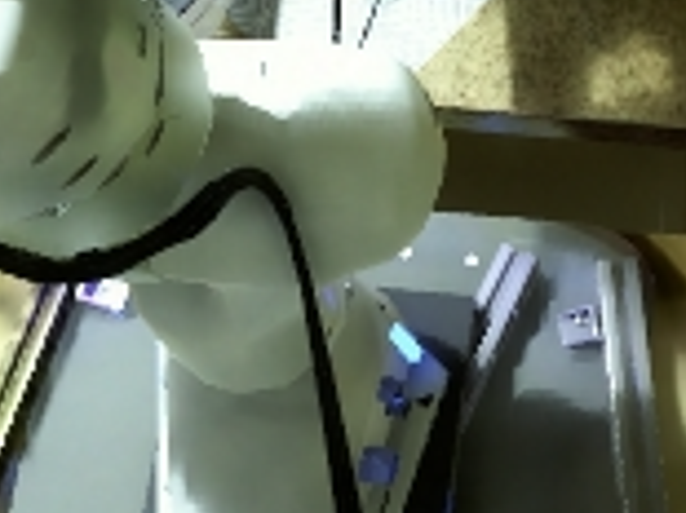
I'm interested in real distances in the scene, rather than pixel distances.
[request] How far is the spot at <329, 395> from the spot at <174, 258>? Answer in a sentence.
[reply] In the real scene, the spot at <329, 395> and the spot at <174, 258> are separated by 9.6 centimeters, point to point.
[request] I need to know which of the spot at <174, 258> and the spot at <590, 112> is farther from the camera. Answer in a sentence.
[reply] Between the spot at <174, 258> and the spot at <590, 112>, the one lying at greater depth is the spot at <590, 112>.
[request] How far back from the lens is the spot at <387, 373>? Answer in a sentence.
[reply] The distance between the camera and the spot at <387, 373> comes out to 106.8 centimeters.
